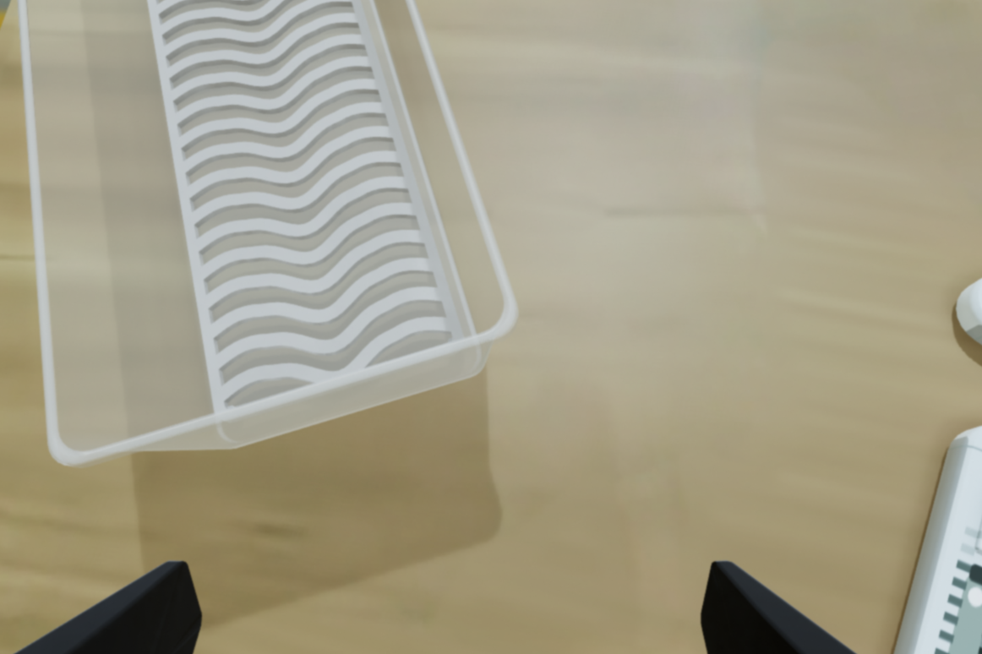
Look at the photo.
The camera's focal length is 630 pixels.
**Question:** What's the gripper-frame vertical offset between the gripper's line and the wavy ribbed tray @ (x=284, y=128)?
**Answer:** Should be 5.4 cm up.

**Question:** Distance from the end of the fingers to the point at (x=411, y=301), please.
**Answer:** The point at (x=411, y=301) is 11.8 cm away.

**Question:** Would a 30 cm advance of the TCP along its approach vector fall short of the wavy ribbed tray @ (x=284, y=128)?
**Answer:** No

**Question:** Need the left-right offset of the wavy ribbed tray @ (x=284, y=128) wrt the fingertips.
**Answer:** Close to 6.8 cm to the left.

**Question:** For the point at (x=367, y=361), what's the left/right correction for the gripper?
**Answer:** From here, 3.2 cm to the left.

